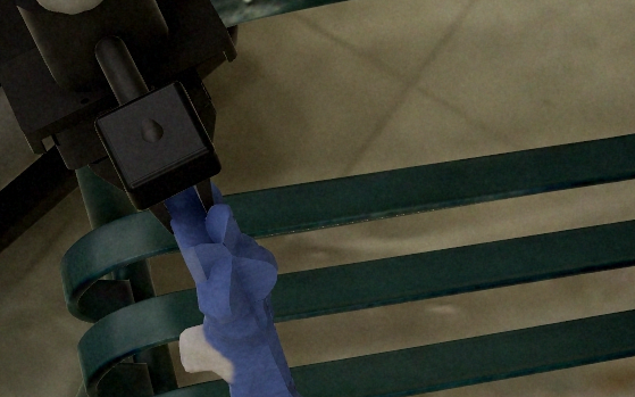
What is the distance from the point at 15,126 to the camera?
7.750 ft

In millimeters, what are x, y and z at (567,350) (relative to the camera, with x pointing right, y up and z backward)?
(159, -97, -2079)

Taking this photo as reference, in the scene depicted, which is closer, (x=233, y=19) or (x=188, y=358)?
(x=188, y=358)

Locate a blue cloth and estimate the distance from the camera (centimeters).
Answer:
(248,317), 154.7 centimeters

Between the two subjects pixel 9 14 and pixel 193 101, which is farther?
pixel 9 14

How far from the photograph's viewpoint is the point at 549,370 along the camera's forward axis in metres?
2.07

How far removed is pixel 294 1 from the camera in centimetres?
195.9

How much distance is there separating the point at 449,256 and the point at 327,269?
8.0cm

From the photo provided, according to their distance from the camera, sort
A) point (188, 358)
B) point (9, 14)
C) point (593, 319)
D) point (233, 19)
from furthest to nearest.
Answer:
1. point (9, 14)
2. point (593, 319)
3. point (233, 19)
4. point (188, 358)

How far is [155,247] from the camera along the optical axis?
81.71 inches

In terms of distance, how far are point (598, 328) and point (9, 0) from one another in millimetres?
551

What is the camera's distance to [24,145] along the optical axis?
237.2cm

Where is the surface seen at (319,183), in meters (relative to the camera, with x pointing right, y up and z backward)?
(0.001, 0.010, -2.110)

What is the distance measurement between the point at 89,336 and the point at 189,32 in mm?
628

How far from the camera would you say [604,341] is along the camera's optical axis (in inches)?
82.09

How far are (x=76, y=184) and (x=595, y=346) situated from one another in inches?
21.28

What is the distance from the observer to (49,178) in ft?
8.00

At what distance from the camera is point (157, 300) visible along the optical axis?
2058 mm
